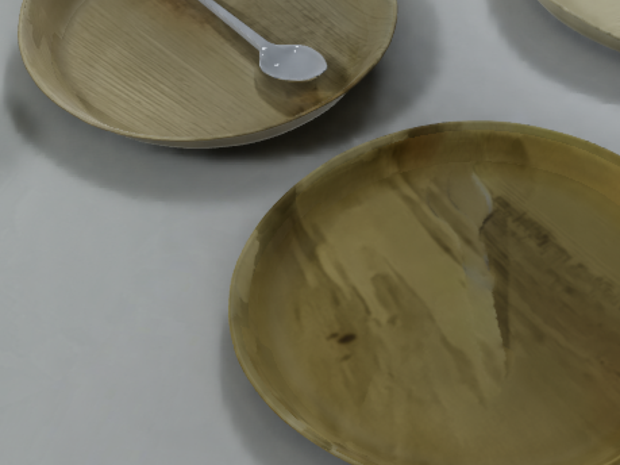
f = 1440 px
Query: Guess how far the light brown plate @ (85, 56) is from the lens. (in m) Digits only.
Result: 0.953
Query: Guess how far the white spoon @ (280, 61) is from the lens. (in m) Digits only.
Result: 0.945
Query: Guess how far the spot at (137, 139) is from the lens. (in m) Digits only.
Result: 0.883
